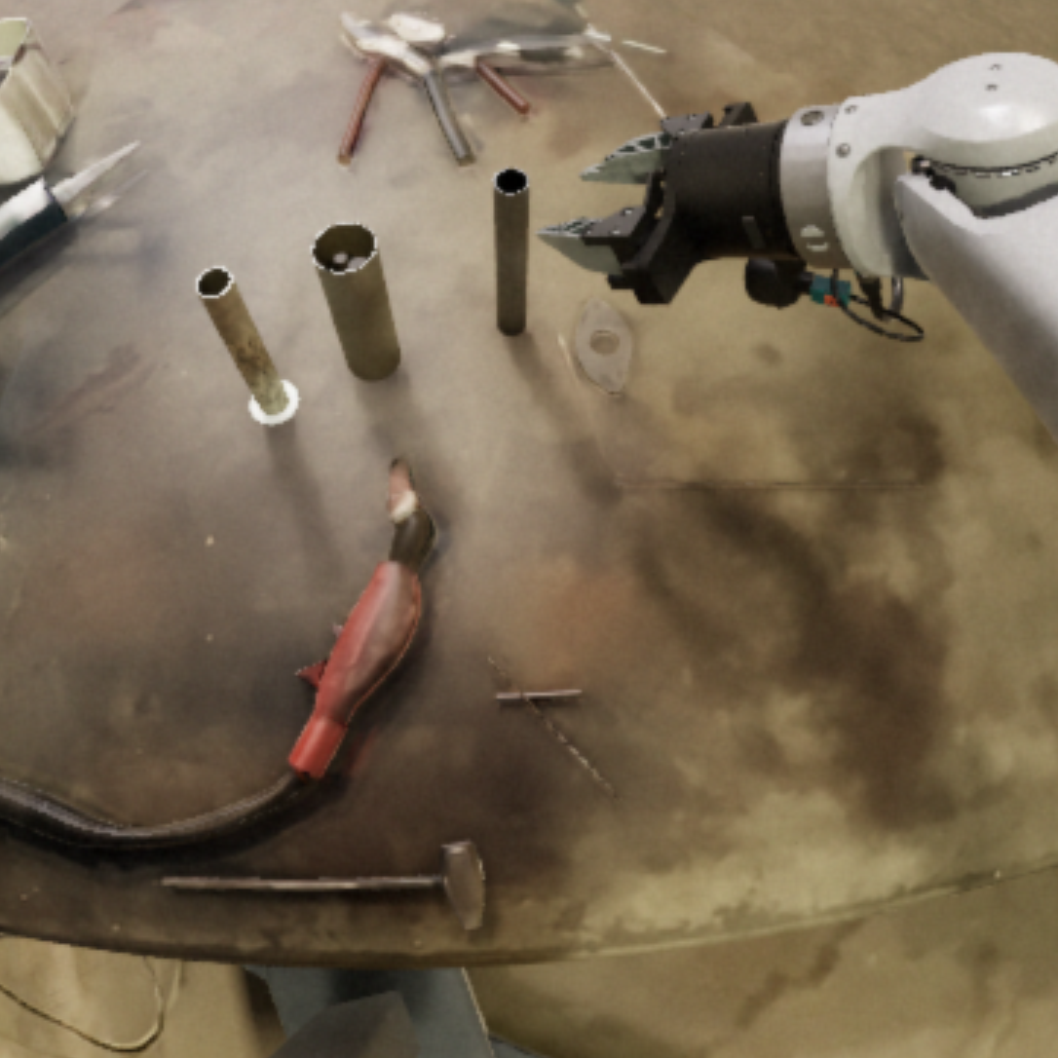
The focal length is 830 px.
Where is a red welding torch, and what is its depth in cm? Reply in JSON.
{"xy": [358, 664], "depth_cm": 49.1}
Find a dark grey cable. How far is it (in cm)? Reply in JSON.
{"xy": [13, 799], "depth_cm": 46.2}
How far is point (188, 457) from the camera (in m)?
0.588
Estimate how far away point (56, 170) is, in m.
0.725
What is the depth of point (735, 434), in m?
0.577
